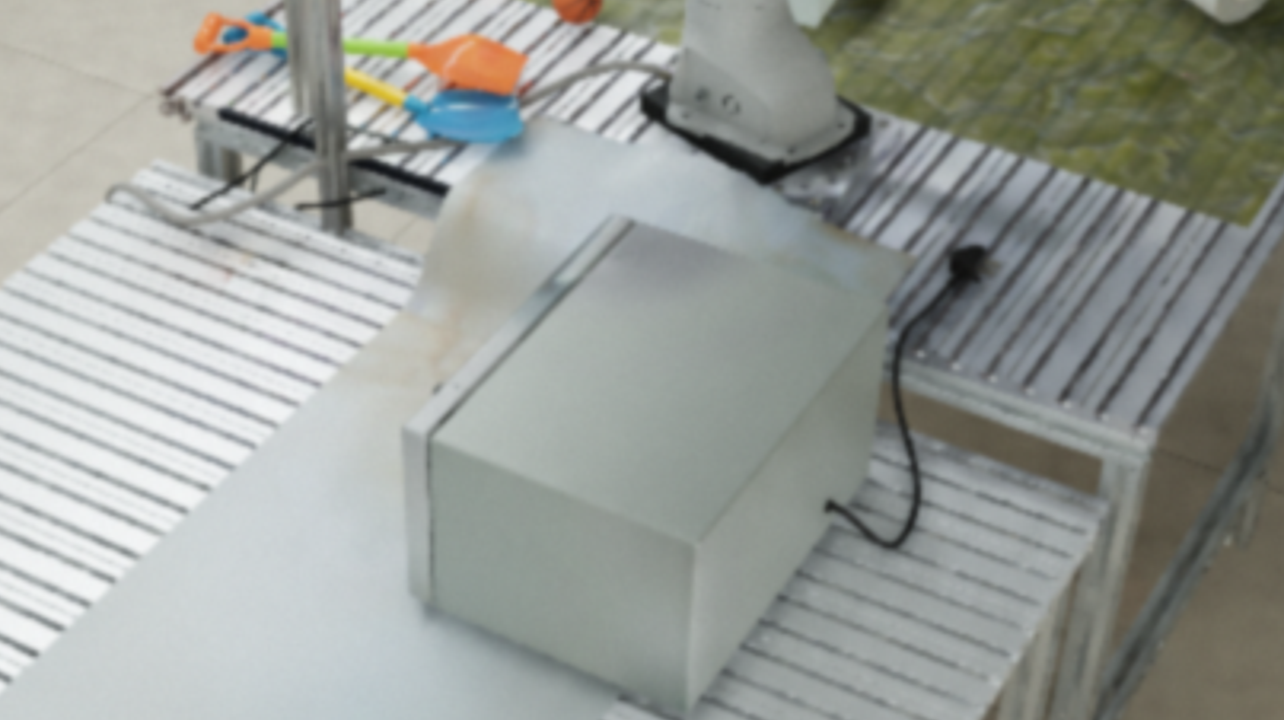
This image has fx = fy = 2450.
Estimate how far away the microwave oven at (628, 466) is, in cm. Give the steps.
Actual size ≈ 44.9 cm
Endpoints: (548, 654), (722, 248)
Size in pixels = √((722 − 548)² + (654 − 248)²) = 442 px
Distance from the camera = focal length × actual size ÷ size in pixels = 2450 × 44.9 ÷ 442 = 248.9 cm
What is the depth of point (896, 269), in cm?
262.7
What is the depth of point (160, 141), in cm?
417.4
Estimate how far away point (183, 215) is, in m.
2.86
